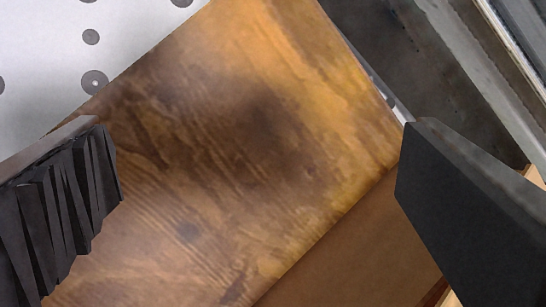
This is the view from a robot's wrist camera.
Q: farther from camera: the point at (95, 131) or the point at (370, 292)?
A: The point at (370, 292) sits farther back.
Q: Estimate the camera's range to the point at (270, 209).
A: Estimated at 22.1cm.
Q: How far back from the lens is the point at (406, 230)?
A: Looks like 19.2cm.
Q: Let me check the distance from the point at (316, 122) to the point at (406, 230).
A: Around 7.8cm, point to point.
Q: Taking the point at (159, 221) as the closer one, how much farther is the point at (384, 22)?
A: Just about 42.9cm.
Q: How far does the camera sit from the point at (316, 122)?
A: Approximately 22.5cm.
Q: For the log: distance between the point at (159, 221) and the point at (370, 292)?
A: About 11.2cm apart.
